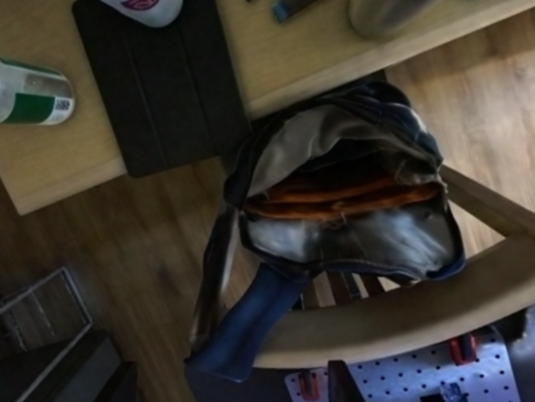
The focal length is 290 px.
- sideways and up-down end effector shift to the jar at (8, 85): left: 25 cm; up: 21 cm
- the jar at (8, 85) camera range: 32 cm
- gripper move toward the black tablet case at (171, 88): left: 9 cm; up: 24 cm; forward: 24 cm
